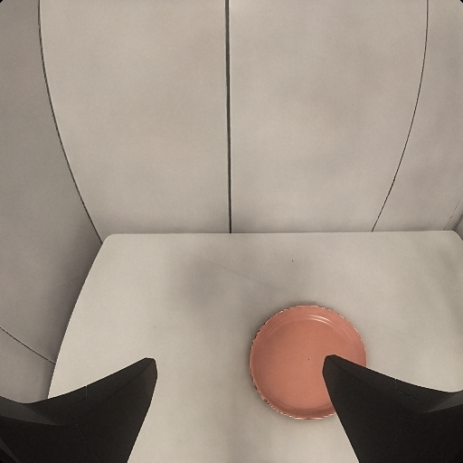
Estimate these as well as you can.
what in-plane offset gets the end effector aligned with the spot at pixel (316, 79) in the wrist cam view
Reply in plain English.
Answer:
Translate 14.5 cm to the right and 31.8 cm up.
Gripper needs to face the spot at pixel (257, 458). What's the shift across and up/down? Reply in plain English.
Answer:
Shift it 3.3 cm to the right and 26.7 cm down.
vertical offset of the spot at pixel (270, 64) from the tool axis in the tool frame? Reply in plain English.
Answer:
In the end effector's frame, the vertical correction needed to align with the spot at pixel (270, 64) is 33.0 cm up.
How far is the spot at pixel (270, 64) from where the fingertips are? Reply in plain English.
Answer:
That's about 40.5 cm.
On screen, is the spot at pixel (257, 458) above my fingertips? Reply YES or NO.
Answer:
NO.
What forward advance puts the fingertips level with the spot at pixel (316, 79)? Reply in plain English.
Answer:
That'd be 23.8 cm.
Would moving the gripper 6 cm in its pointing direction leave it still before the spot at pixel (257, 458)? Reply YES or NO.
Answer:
YES
